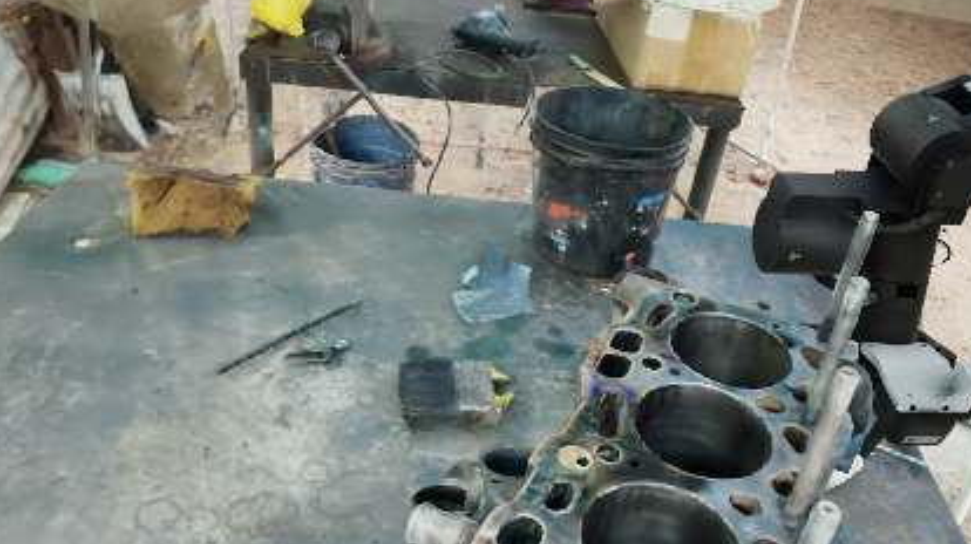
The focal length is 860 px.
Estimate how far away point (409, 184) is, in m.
2.293
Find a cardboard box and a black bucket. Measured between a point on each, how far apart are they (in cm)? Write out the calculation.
Cardboard box: at (632, 22), depth ~ 166.8 cm
Black bucket: at (580, 195), depth ~ 95.9 cm
Offset in the image plane ~ 42.2 cm
Depth offset = 166.8 - 95.9 = 70.9 cm
Distance = sqrt(offset in the image plane**2 + depth offset**2) = sqrt(42.2**2 + 70.9**2) = 82.5 cm
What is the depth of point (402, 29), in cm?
178.9
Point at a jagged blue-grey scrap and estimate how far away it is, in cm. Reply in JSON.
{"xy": [486, 294], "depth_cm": 97.6}
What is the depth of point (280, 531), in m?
0.677
